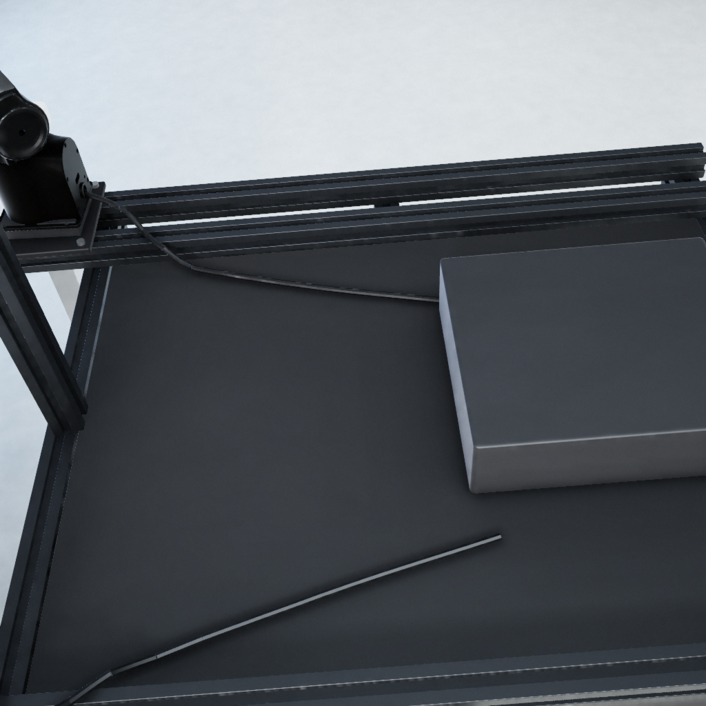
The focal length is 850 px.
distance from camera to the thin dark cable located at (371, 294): 90 cm
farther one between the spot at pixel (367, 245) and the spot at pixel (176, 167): The spot at pixel (176, 167)
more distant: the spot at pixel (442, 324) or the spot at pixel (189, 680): The spot at pixel (442, 324)
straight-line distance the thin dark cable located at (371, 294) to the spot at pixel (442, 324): 9 cm
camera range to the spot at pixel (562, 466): 71 cm
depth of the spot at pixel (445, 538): 71 cm
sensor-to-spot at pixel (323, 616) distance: 67 cm
